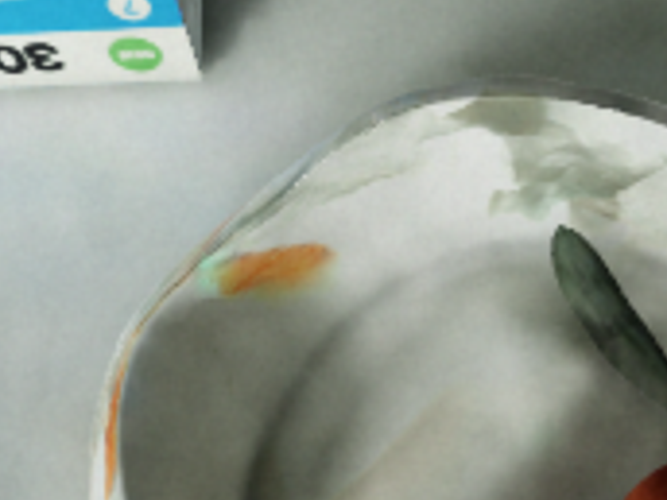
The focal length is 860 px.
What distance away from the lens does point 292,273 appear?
32.5cm

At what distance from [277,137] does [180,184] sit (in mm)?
46

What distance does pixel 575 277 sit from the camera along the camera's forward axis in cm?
31.2

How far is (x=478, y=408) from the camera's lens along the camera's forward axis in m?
0.306

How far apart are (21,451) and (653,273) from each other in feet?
0.805

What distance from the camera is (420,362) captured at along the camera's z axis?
0.324 m

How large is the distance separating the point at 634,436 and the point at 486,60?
0.631 feet

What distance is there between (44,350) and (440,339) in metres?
0.148

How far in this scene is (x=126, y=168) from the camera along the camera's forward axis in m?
0.394

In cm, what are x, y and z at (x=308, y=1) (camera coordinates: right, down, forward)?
(-1.0, -12.5, 43.5)

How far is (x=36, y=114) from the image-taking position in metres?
0.412

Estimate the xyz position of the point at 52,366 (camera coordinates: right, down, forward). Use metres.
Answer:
(-0.099, 0.042, 0.352)

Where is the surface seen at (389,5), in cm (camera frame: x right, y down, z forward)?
(3.0, -12.3, 43.0)

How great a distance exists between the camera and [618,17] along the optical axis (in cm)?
41.6

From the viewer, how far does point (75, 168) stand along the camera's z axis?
396 millimetres

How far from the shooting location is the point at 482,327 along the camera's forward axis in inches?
12.65
